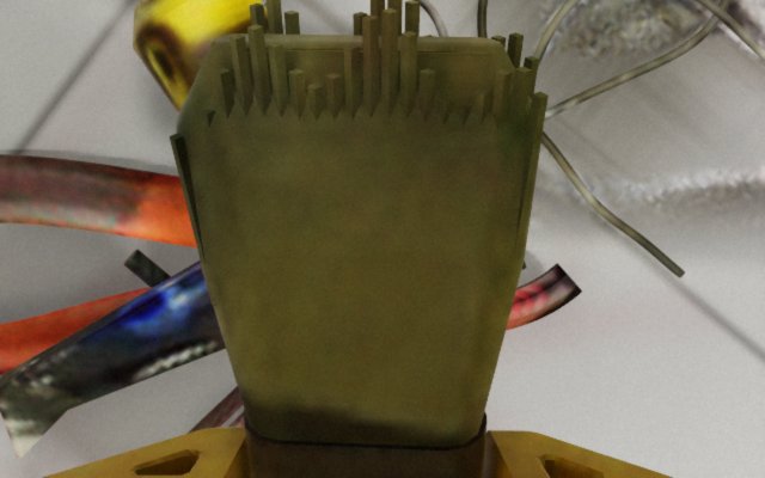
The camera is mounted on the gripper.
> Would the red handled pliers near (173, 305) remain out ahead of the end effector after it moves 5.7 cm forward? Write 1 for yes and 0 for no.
1
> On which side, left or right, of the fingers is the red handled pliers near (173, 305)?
left
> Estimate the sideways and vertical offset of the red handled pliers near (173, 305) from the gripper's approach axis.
5.4 cm to the left; 6.1 cm down
